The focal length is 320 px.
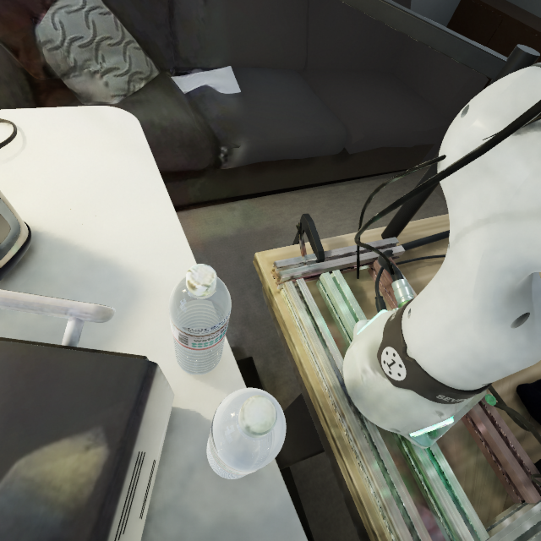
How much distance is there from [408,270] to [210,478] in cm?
52.9

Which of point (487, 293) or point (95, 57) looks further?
point (95, 57)

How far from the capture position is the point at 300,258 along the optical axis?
588 millimetres

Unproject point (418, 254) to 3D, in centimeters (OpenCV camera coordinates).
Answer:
(32.7, -3.6, 70.7)

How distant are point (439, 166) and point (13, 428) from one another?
0.337 metres

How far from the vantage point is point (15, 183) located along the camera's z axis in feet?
1.825

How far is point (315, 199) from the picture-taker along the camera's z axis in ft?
6.044

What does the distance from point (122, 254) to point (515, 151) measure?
504 mm

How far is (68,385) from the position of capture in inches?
8.26

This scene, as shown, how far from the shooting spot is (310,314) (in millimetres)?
540

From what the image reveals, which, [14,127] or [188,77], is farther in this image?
[188,77]

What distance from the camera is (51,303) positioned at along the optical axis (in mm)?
234

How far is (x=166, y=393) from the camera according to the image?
30.6 centimetres

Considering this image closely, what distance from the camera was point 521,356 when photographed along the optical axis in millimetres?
266

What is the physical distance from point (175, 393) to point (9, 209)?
0.330 metres

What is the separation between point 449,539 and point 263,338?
3.005ft

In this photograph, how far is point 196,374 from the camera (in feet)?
1.411

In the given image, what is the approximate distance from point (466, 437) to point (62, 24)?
1.668m

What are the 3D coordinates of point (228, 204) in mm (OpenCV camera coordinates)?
(-220, -348, 1687)

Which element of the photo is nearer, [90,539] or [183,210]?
[90,539]

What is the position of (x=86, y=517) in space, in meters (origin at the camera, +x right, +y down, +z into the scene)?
(-0.100, 0.134, 0.174)

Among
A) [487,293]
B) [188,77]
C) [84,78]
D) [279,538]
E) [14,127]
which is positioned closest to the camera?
[487,293]

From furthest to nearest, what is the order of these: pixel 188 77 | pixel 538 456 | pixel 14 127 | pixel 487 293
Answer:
pixel 188 77
pixel 14 127
pixel 538 456
pixel 487 293
